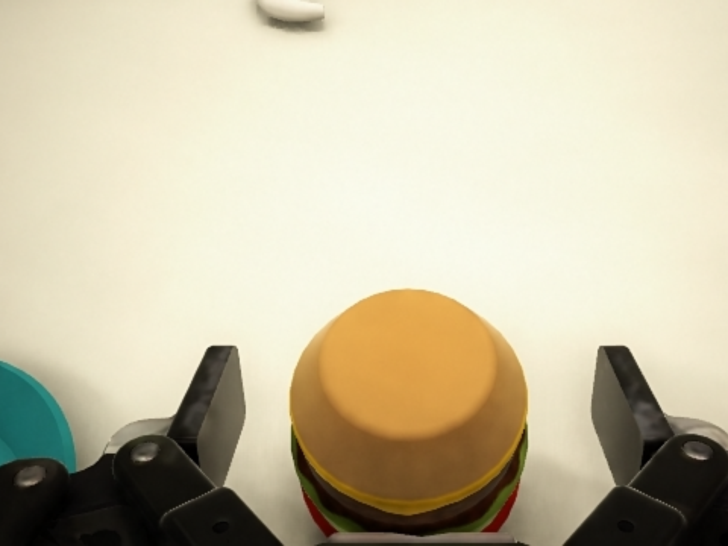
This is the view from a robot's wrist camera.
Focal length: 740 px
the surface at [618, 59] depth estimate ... 302 mm
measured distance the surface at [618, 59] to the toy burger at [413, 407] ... 224 mm
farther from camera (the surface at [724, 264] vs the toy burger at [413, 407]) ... the surface at [724, 264]
